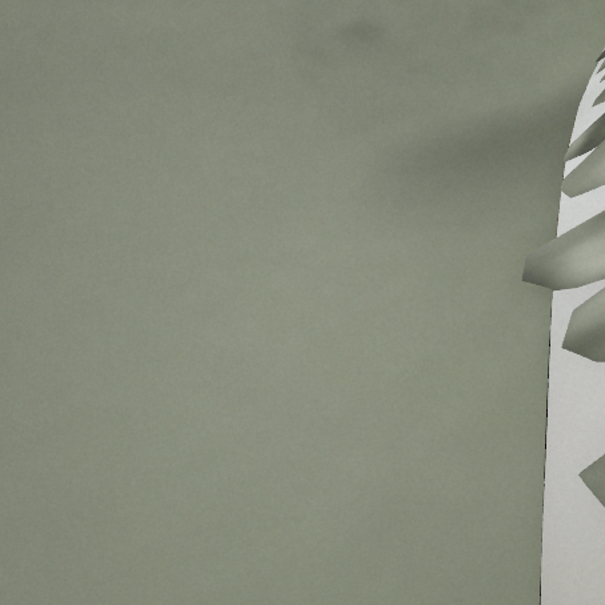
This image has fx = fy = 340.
What distance separates the point at (239,475) from the camera? Reply in plain English.
Answer: Roughly 5.3cm from the viewpoint.
Which one's further back, the point at (56,213) or the point at (333,464)? Reply in plain English.
Answer: It would be the point at (56,213).
How far does the camera sit from the point at (101,325)? Reply in plain English.
Answer: About 7.8cm.
Nearer to camera: the point at (117,347), or the point at (319,63)? Reply in plain English.
Answer: The point at (117,347) is in front.
Tell me how far into the scene the point at (123,113) sits, measured from the camera. Reply in plain English.
Answer: Maybe 12.8cm.
Not the pixel distance, the real one: how far is the point at (101,325) from the point at (123,113)? Reply in plain English.
Answer: About 10.7cm apart.
